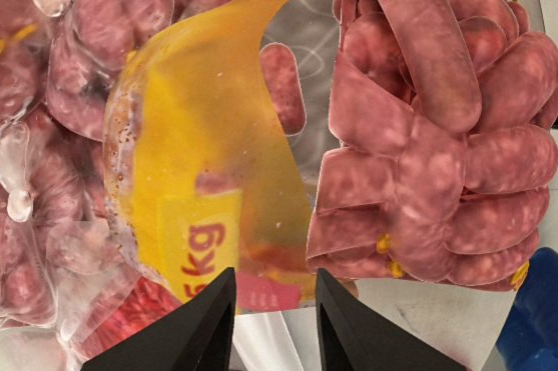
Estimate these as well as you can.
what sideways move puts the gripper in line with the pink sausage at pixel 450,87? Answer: The left/right gap between the gripper fingers and the pink sausage at pixel 450,87 measures 8.9 cm right.
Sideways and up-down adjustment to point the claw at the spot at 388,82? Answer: Depth aside, aligning with the spot at 388,82 needs a move of 7.1 cm right and 7.8 cm up.
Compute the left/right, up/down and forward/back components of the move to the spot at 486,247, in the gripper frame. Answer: In the end effector's frame, the offset from the fingertips to the spot at 486,247 is 13.7 cm right, 1.2 cm down and 3.0 cm forward.
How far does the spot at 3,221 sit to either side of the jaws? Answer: With respect to the gripper tips, the lateral displacement of the spot at 3,221 is 23.2 cm left.
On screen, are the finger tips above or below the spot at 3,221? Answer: In the camera image, the finger tips are below the spot at 3,221.
